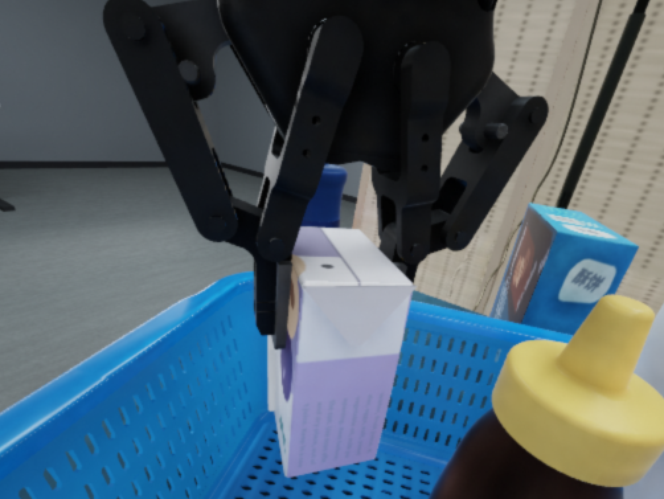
Question: Tell me the distance from the viewpoint to the spot at <312, 24>.
A. 48 mm
B. 101 mm
C. 22 mm
Answer: B. 101 mm

Question: Tell me the distance from the viewpoint to the small box at <318, 384>.
A. 181 mm
B. 119 mm
Answer: B. 119 mm

Question: Tell me the distance from the viewpoint to the spot at <347, 49>.
A. 242 mm
B. 97 mm
C. 153 mm
Answer: B. 97 mm

Question: Tell me the distance from the viewpoint to the spot at <647, 66>.
A. 1323 mm
B. 380 mm
C. 710 mm
Answer: C. 710 mm

